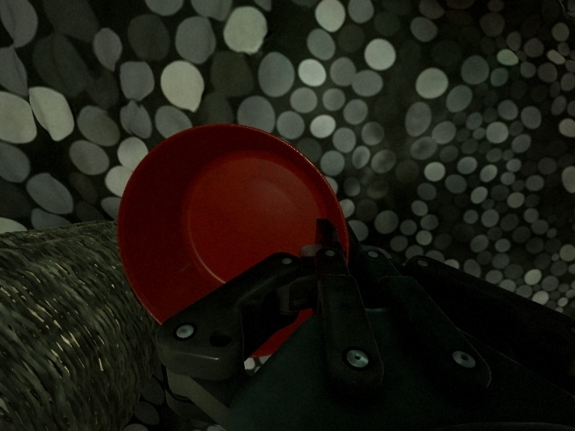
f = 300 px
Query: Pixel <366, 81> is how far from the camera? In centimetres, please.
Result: It's about 30.8 centimetres away.
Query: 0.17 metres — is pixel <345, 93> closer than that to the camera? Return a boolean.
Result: False
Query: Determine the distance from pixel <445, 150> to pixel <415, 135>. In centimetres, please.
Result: Estimated: 3.8 centimetres.
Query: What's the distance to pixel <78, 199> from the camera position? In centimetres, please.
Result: 37.4 centimetres, roughly.
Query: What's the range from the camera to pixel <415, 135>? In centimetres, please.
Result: 32.8 centimetres, roughly.
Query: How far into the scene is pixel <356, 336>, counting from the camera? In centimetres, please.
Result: 7.6 centimetres.
